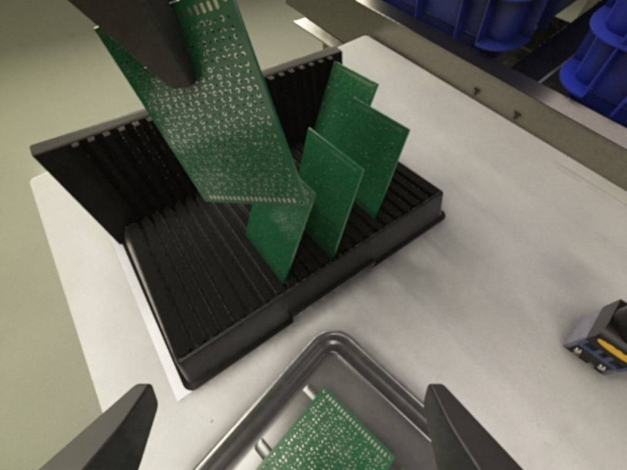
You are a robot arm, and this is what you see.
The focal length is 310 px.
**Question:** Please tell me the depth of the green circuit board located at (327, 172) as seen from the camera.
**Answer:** 0.219 m

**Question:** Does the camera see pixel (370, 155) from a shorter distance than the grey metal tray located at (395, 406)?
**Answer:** no

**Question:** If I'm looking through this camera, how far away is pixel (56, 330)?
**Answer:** 1.118 m

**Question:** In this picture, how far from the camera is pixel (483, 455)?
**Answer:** 0.068 m

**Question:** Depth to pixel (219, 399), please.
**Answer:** 0.221 m

